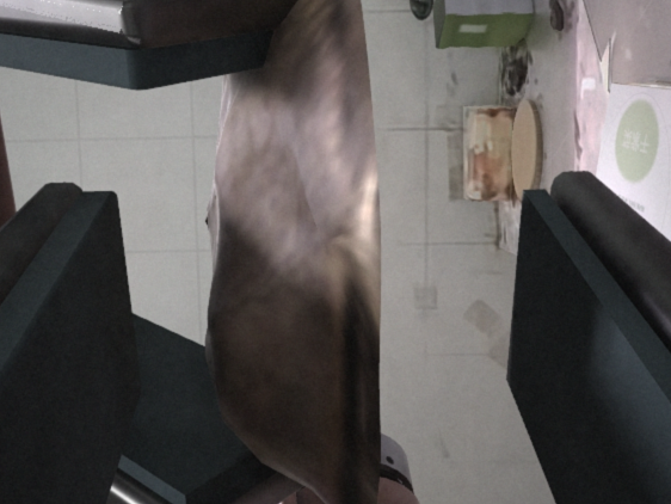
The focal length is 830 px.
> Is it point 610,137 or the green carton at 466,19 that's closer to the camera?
Point 610,137
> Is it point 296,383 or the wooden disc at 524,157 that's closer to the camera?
Point 296,383
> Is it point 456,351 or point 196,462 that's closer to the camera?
Point 196,462
